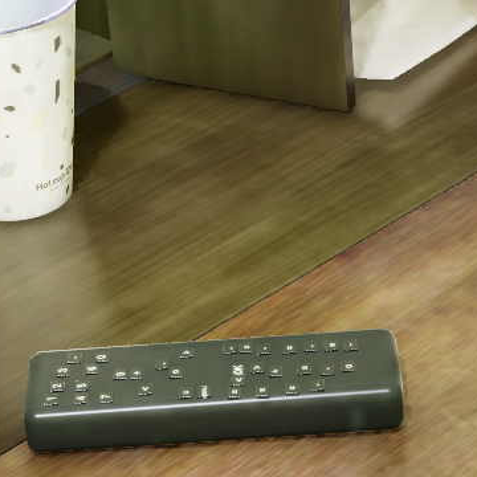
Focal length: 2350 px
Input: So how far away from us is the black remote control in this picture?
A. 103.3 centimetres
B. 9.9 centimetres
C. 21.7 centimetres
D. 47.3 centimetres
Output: A. 103.3 centimetres
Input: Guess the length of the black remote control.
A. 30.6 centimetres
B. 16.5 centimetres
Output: B. 16.5 centimetres
